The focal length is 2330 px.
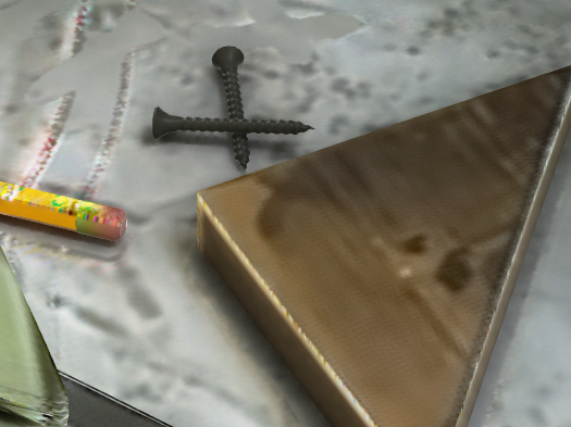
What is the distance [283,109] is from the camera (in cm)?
56.1

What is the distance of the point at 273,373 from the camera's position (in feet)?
1.641

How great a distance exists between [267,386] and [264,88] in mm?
96

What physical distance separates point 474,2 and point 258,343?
13.0 centimetres

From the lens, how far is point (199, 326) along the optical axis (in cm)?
50.9

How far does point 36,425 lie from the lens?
0.411 m

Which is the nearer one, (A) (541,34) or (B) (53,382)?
(B) (53,382)

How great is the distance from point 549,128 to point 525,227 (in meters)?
0.030

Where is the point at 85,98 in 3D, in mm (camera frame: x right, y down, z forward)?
(-48, -28, 562)

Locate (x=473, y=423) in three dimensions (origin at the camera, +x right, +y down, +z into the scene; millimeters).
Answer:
(40, 44, 491)

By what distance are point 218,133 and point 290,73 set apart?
1.11 inches

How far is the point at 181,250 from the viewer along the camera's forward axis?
1.725 feet

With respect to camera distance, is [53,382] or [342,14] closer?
[53,382]

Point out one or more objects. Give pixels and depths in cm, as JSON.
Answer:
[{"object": "black screw", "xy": [210, 125], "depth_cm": 54.6}, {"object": "loose screw", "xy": [227, 53], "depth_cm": 56.4}, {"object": "yellow pencil", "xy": [94, 220], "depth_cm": 52.3}, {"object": "brown triangular block", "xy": [401, 259], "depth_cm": 50.0}]

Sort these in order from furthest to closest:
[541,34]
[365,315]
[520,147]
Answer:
[541,34]
[520,147]
[365,315]

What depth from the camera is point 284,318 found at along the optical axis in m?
0.491

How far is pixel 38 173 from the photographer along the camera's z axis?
1.781 ft

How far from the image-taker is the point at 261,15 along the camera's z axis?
586 millimetres
